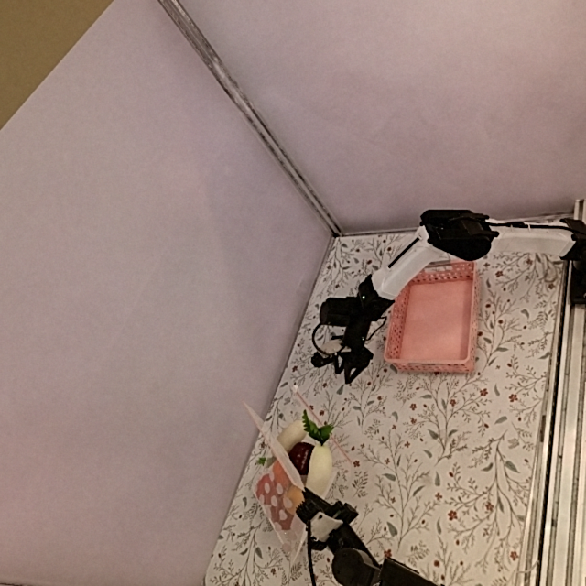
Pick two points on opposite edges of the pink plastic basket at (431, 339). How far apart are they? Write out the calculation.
Physical size ≈ 29.6 cm
Edges: (428, 371), (436, 261)
Size in pixels = √((436 - 428)² + (371 - 261)²) = 110 px
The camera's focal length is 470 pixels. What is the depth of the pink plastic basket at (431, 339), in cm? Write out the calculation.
Distance = focal length × physical size / size in pixels = 470 × 29.6 / 110 = 126.5 cm
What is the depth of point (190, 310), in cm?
116.6
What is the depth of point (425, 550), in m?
0.970
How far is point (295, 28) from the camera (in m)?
1.061
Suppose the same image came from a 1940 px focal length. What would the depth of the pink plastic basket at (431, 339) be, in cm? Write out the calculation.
Distance = focal length × physical size / size in pixels = 1940 × 29.6 / 110 = 522.0 cm
